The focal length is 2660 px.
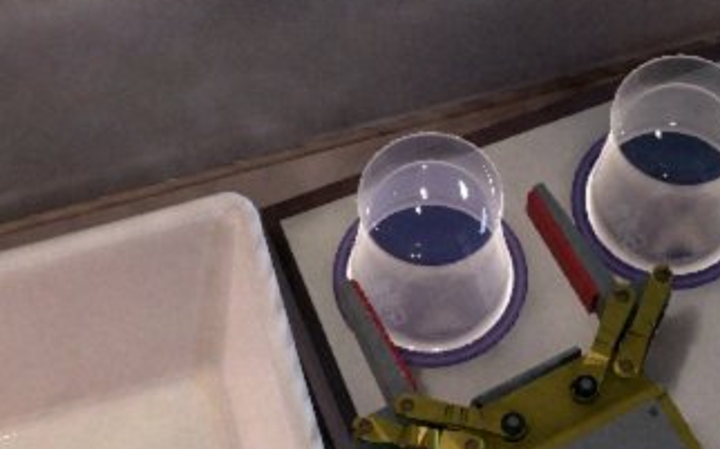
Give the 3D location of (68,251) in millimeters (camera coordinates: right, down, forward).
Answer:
(-126, 12, 1153)

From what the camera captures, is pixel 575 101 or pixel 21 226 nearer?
pixel 575 101

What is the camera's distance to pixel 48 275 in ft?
3.808

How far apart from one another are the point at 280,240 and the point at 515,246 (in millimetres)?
108

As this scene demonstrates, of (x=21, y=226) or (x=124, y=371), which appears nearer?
(x=124, y=371)

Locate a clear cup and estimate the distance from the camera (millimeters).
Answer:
(452, 289), 1155 millimeters

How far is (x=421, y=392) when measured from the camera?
1.193 metres

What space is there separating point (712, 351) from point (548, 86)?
0.218 metres

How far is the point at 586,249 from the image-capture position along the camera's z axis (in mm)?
1142

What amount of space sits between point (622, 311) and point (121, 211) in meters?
0.319

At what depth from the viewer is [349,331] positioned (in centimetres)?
120.6

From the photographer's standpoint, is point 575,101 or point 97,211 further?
point 97,211

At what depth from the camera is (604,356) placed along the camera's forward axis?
1117 millimetres

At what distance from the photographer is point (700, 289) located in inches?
47.70

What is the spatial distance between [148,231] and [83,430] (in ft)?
0.421

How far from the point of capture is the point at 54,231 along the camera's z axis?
1.337 metres

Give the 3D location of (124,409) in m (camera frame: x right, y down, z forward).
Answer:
(-0.110, 0.086, 1.241)

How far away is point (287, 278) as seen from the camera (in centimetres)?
121.9
